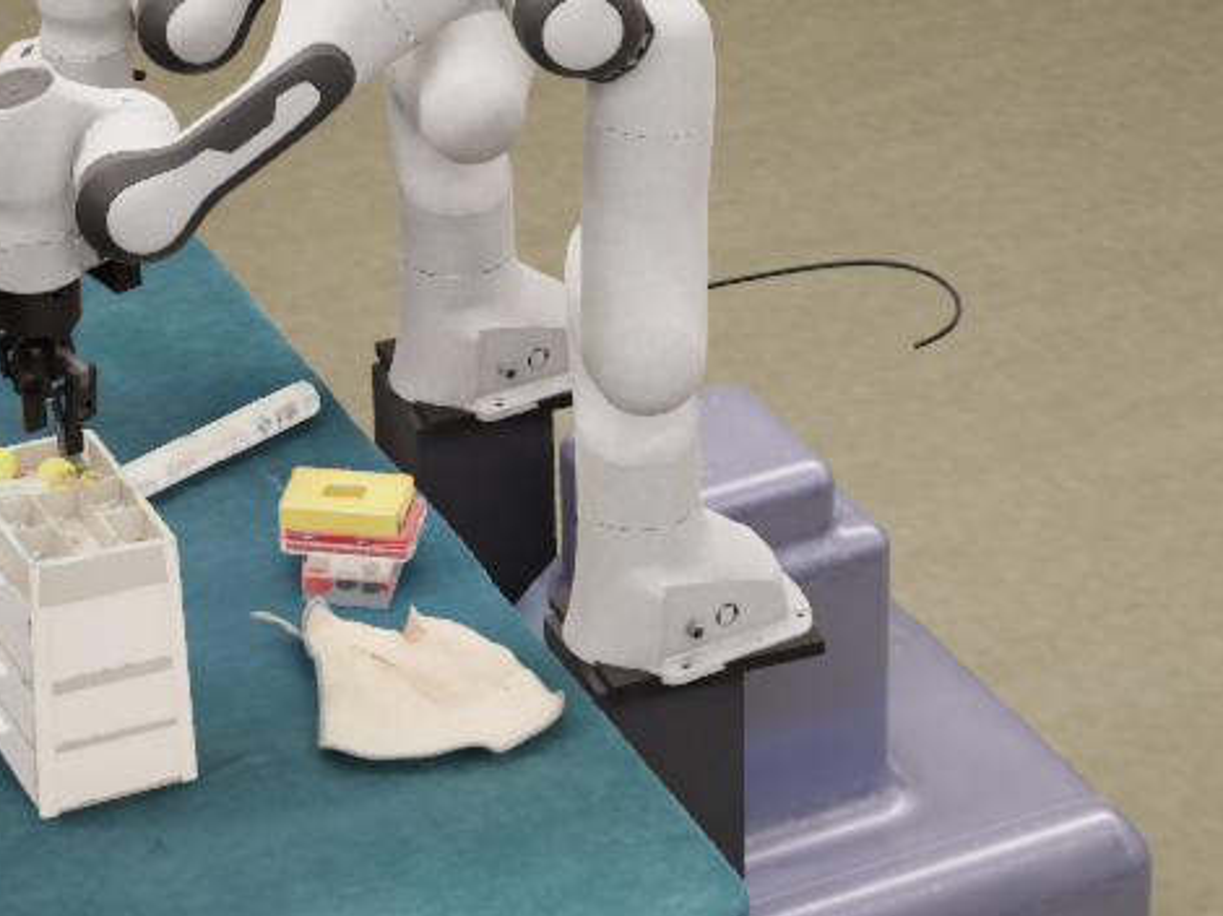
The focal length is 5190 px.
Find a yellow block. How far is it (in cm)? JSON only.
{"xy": [386, 500], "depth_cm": 474.3}
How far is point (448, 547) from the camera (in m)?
4.82
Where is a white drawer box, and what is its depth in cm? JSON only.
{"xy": [89, 703], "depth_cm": 442.9}
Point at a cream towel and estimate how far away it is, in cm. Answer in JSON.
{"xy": [362, 701], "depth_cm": 457.0}
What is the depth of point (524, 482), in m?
5.09
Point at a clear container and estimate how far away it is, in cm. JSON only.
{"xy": [344, 586], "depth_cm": 473.5}
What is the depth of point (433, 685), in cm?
459.6
